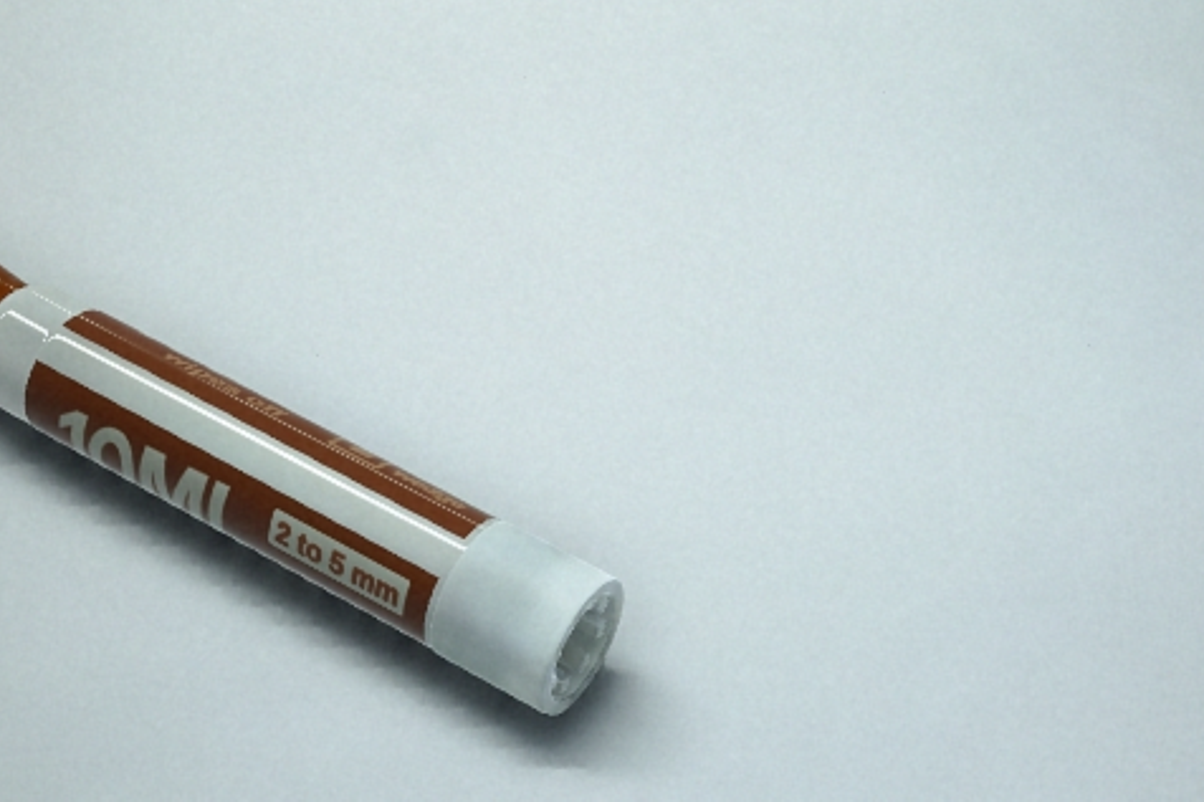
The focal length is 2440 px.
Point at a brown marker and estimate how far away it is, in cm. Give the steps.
Position in the image: (59, 360)
Opposite edges: (259, 553), (327, 430)
Apparent size = √((327 − 259)² + (553 − 430)²) = 141 px
Physical size ≈ 1.7 cm
Distance = focal length × physical size ÷ apparent size = 2440 × 1.7 ÷ 141 = 29.4 cm
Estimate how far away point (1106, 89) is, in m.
0.420
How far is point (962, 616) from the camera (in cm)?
31.7
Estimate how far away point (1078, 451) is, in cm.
34.4
